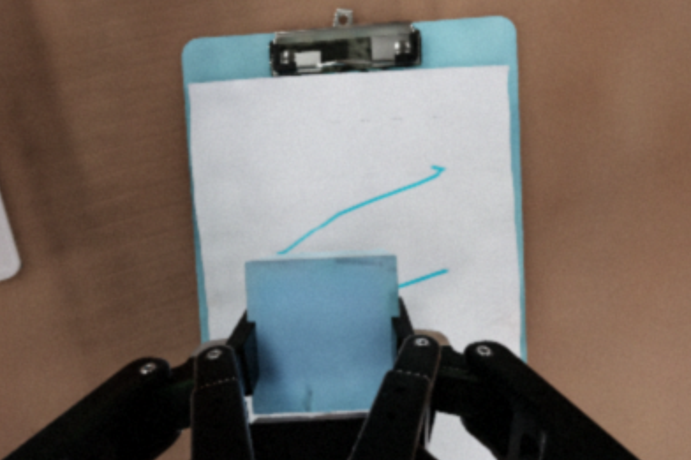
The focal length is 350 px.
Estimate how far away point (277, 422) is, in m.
0.088
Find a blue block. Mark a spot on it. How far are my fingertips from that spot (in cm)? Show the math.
Where the fingertips would meet: pixel (328, 316), depth ≈ 16.4 cm
Blue block: pixel (351, 316), depth ≈ 13.8 cm
Ahead = object depth - fingertip depth = 13.8 - 16.4 = -2.6 cm
Right of the fingertips ≈ 1.1 cm
Down from the fingertips ≈ -0.4 cm
Distance = sqrt(ahead^2 + right^2 + down^2) = sqrt((-2.6)^2 + 1.1^2 + (-0.4)^2) = 2.9 cm
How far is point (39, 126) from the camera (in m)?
0.251
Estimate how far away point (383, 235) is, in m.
0.235
